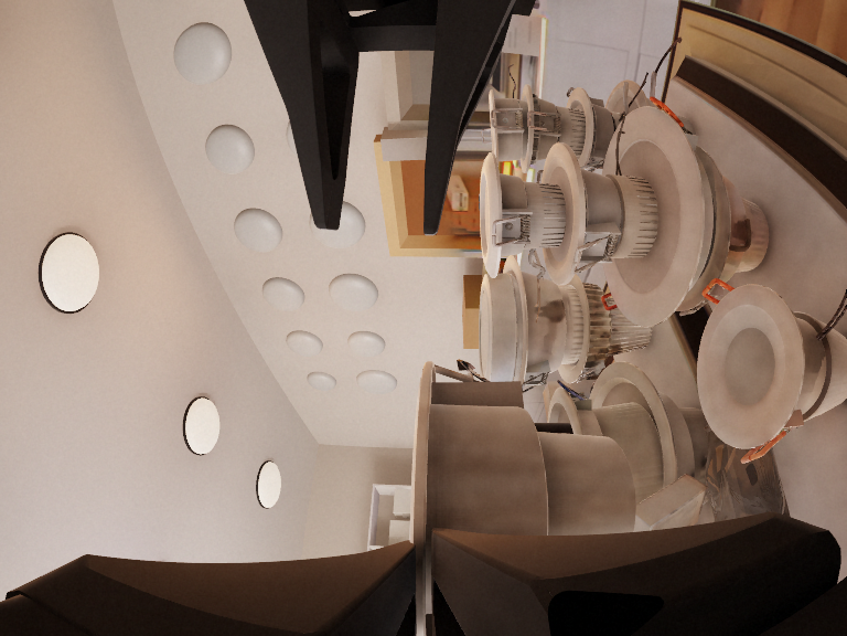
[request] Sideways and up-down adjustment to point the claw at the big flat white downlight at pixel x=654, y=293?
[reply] Right by 6.7 inches / up by 3.7 inches.
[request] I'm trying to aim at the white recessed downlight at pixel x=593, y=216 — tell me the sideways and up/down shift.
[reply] Right by 4.5 inches / up by 5.6 inches.
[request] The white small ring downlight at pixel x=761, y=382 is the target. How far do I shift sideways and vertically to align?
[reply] Right by 7.2 inches / up by 1.2 inches.
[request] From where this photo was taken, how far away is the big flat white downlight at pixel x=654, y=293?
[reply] 9.9 inches.
